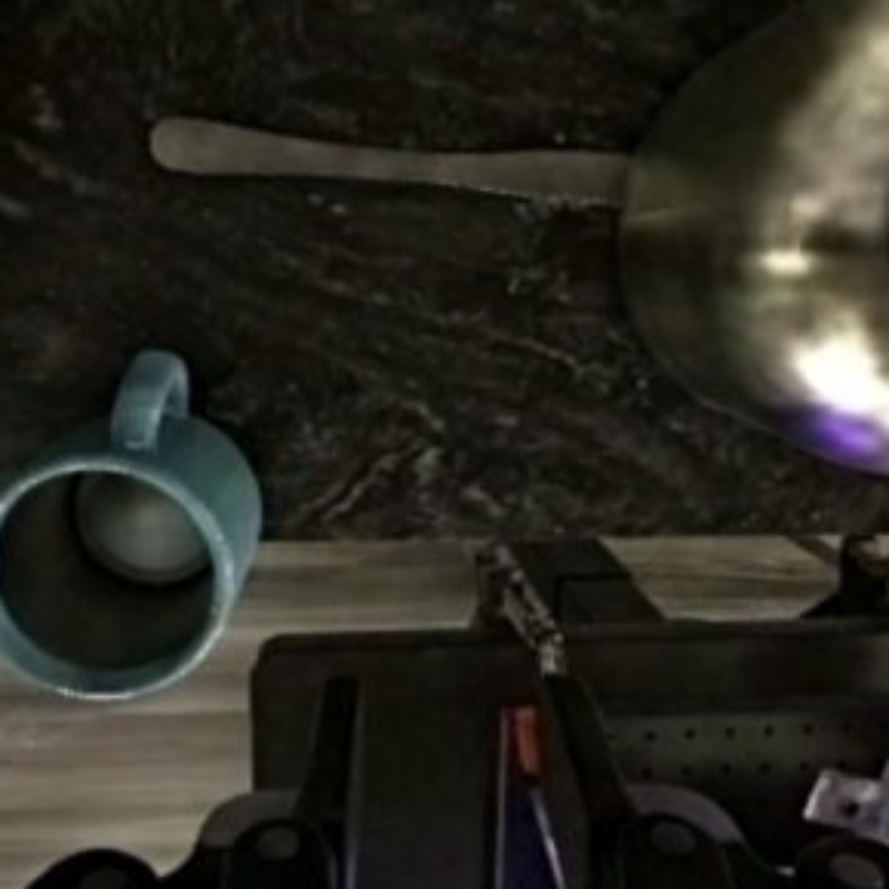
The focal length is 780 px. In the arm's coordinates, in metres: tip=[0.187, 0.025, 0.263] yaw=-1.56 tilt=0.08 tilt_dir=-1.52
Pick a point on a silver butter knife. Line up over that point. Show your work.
Silver butter knife: pixel (272, 155)
Going straight down, the gripper lands at: (388, 459)
Gap right in the image ≈ -0.045 m
Gap up in the image ≈ 0.121 m
Image right, in the arm's axes = (cos(yaw), sin(yaw)) = (cos(-1.56), sin(-1.56)) = (0.011, -1.000)
Image up, in the arm's axes = (-sin(yaw), cos(yaw)) = (1.000, 0.011)
Move = gap right · image right + gap up · image up = -0.045 · (0.011, -1.000) + 0.121 · (1.000, 0.011) = (0.121, 0.046) m
New position = tip + move = (0.187, 0.025) + (0.121, 0.046) = (0.308, 0.071) m
Length of the move = √(0.121² + 0.046²) = 0.129 m
Lined up to begin with (within 0.02 m)? 0.129 ≥ 0.02, so no
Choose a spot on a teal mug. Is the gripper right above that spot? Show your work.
Teal mug: pixel (158, 509)
Going straight down, the gripper lands at: (388, 459)
Gap right in the image ≈ -0.095 m
Gap up in the image ≈ -0.017 m
Image right, in the arm's axes = (cos(yaw), sin(yaw)) = (cos(-1.56), sin(-1.56)) = (0.011, -1.000)
Image up, in the arm's axes = (-sin(yaw), cos(yaw)) = (1.000, 0.011)
Move = gap right · image right + gap up · image up = -0.095 · (0.011, -1.000) + (-0.017) · (1.000, 0.011) = (-0.018, 0.095) m
New position = tip + move = (0.187, 0.025) + (-0.018, 0.095) = (0.169, 0.120) m
Length of the move = √((-0.018)² + 0.095²) = 0.097 m
Lined up (within 0.02 m)? 0.097 ≥ 0.02, so no
